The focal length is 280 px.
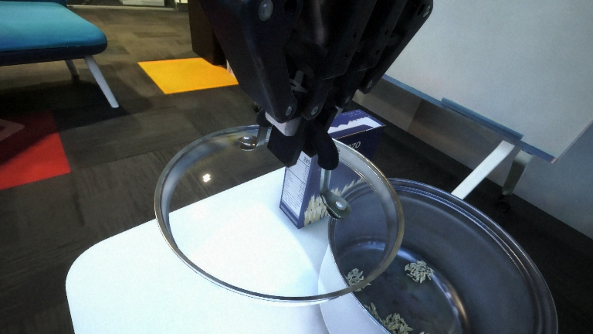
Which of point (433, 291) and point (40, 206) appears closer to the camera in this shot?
point (433, 291)

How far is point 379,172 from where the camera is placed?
0.752 feet

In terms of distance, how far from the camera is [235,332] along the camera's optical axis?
250 mm

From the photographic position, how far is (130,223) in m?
1.050

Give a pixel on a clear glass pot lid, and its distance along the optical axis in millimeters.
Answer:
[214,206], 160 millimeters

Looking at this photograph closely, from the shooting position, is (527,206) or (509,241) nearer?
(509,241)

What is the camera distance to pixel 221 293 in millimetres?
275

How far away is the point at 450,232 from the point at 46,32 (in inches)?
68.40

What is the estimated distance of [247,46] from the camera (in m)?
0.086

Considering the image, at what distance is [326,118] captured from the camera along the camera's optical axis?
6.35 inches

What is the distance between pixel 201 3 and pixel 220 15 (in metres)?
0.010

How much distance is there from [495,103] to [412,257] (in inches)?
41.05

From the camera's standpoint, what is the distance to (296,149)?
15.9 centimetres

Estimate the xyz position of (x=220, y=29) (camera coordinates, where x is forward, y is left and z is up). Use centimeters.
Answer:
(9.4, 2.6, 4.6)

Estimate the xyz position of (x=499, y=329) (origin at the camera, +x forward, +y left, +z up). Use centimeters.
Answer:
(24.2, -17.4, -13.9)

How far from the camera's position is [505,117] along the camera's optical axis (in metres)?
1.075

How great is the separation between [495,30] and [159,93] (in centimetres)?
185.8

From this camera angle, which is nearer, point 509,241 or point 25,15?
point 509,241
